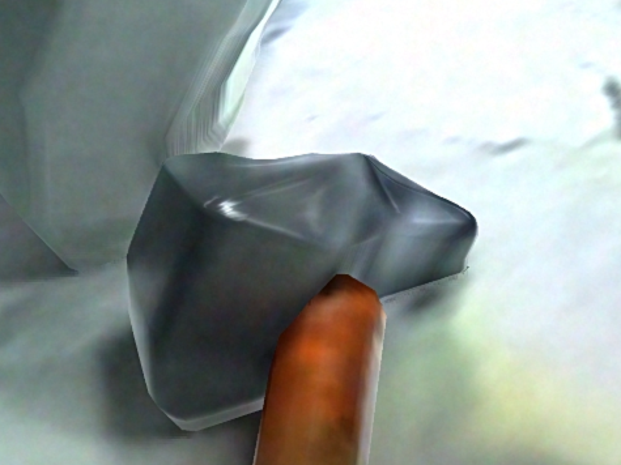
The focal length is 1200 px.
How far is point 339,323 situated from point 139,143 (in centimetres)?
12.3

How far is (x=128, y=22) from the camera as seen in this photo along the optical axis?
428mm

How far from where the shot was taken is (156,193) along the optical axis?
407mm

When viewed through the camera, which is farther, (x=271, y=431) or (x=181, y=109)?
(x=181, y=109)

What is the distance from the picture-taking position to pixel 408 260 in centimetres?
44.1

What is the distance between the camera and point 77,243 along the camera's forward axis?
46.2 centimetres

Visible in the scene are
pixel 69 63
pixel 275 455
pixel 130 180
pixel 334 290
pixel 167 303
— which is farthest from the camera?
pixel 130 180

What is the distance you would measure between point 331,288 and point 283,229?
0.033m

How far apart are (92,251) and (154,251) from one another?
0.281ft

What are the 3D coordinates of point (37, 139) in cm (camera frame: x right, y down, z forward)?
(-9.8, -3.4, 43.2)

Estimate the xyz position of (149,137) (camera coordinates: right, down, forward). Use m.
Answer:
(-0.061, -0.036, 0.458)

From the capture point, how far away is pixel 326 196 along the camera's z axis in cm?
39.2

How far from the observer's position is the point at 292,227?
374mm

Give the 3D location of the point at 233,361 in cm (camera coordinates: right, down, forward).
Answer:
(-2.5, 4.1, 38.1)

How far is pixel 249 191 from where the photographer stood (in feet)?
1.220

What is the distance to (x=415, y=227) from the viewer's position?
0.438 meters

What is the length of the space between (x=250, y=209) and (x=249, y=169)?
34 millimetres

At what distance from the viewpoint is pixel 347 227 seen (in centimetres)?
39.5

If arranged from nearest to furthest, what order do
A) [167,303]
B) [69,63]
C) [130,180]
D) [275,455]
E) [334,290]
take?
[275,455] < [167,303] < [334,290] < [69,63] < [130,180]

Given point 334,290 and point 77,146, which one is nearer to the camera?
point 334,290

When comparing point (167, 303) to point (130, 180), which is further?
point (130, 180)

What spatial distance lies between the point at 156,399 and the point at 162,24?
0.459 ft

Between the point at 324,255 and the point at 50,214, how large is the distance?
123 millimetres
